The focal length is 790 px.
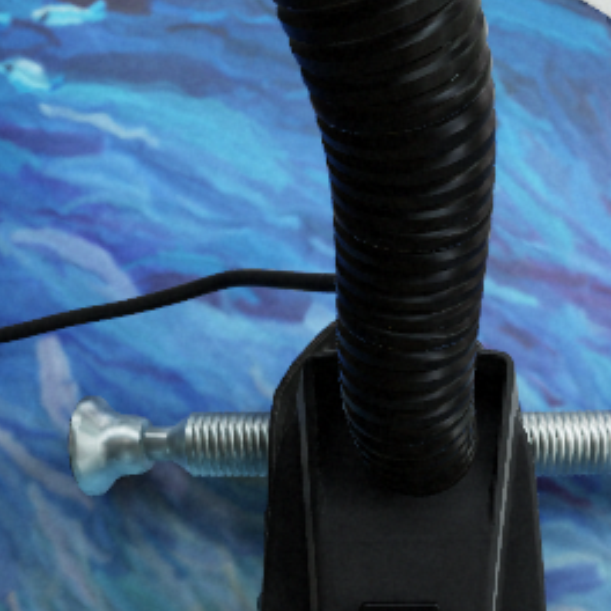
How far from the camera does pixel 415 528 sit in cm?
13.1

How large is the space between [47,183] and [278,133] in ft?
0.224

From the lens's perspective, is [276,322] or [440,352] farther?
[276,322]

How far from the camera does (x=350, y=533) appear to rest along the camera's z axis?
0.132 meters

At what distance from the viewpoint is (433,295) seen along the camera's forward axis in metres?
0.105

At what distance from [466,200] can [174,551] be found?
14.0 cm

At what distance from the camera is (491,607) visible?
0.128 metres

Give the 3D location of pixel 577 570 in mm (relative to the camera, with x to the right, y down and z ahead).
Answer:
(69, 67, 186)

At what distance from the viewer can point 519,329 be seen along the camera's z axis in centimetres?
21.6

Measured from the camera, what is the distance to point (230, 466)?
190mm

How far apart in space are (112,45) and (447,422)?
194 millimetres

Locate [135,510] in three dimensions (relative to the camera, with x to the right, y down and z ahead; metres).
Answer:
(-0.044, 0.055, 0.209)

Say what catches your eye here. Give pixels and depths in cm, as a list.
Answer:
- black lamp power cord (61,320): 19.5 cm

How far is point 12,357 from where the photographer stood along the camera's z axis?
0.758 ft

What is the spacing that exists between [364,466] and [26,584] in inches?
4.51

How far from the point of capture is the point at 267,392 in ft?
0.713
